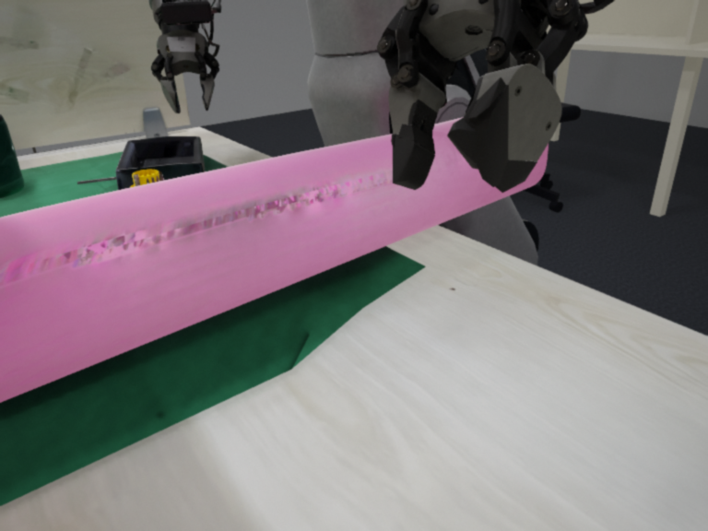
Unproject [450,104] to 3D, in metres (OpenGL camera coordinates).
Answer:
(0.140, 0.234, -0.784)

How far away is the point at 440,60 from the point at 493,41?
5.3cm

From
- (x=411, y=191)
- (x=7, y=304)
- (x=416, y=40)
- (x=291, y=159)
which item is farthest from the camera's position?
(x=411, y=191)

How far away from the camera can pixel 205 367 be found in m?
0.40

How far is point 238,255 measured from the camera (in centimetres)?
42.3

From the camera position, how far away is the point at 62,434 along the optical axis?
0.34 metres

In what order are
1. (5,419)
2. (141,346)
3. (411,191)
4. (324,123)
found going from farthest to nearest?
(324,123), (411,191), (141,346), (5,419)

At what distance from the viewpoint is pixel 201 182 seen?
42.1 centimetres

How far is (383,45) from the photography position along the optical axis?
28.2 centimetres

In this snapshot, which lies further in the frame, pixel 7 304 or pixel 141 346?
pixel 141 346

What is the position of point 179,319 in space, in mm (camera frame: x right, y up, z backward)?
(-133, -41, -411)

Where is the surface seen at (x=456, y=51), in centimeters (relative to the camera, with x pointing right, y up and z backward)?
(5.3, 11.1, -28.1)

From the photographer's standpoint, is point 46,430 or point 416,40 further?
point 46,430

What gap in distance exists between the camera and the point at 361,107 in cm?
75.8

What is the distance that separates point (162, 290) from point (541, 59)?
291mm

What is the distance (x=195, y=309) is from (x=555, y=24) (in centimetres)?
31.0

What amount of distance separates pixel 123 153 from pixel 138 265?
537 mm

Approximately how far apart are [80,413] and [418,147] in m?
0.28

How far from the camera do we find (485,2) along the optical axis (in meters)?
0.24

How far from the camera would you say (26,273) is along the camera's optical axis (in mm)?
335

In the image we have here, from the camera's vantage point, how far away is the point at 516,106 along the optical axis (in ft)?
0.75

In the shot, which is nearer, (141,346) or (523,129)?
(523,129)

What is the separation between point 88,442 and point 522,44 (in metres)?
0.33
